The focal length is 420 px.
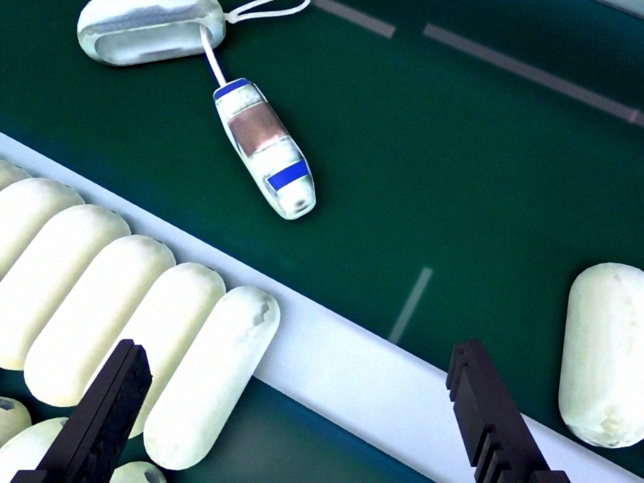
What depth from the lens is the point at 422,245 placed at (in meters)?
0.255

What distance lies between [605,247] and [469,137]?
0.106m

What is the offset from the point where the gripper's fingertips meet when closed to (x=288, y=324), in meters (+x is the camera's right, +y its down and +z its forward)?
(-0.013, 0.014, 0.122)

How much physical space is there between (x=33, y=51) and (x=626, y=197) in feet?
1.345

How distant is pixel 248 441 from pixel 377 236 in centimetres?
13.4

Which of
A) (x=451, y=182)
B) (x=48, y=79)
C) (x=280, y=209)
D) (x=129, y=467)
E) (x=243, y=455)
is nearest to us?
(x=129, y=467)

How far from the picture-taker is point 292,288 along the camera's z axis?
0.246 metres

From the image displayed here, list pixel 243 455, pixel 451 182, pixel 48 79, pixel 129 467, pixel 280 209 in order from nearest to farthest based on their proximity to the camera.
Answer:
pixel 129 467 → pixel 243 455 → pixel 280 209 → pixel 451 182 → pixel 48 79

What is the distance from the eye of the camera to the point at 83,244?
0.211m

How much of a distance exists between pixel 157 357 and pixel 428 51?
264mm

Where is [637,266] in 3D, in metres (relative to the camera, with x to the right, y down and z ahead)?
(0.189, 0.015, 0.252)

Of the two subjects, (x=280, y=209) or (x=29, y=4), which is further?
(x=29, y=4)

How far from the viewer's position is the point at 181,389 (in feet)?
0.609

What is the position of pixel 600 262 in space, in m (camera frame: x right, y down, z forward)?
(0.167, 0.013, 0.253)

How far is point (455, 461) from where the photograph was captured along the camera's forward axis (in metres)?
0.217

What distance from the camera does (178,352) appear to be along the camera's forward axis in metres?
0.203

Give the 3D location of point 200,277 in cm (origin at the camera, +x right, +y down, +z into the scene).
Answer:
(-6.1, 1.8, 21.1)

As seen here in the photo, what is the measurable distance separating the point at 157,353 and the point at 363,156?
16.8 centimetres

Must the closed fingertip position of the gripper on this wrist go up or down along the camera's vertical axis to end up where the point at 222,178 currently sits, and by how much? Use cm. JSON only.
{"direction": "up", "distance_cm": 7.3}

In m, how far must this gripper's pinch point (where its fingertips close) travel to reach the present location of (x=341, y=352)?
0.122

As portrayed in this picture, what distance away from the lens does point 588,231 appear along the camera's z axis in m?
0.259

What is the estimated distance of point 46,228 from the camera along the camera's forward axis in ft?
0.688

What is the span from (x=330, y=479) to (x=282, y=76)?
25.0 cm

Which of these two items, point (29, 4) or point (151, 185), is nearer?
point (151, 185)

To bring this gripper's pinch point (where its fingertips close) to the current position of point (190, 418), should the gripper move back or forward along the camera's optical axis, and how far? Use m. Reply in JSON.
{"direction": "forward", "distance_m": 0.068}

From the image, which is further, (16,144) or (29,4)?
(29,4)

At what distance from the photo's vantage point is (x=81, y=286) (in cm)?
20.0
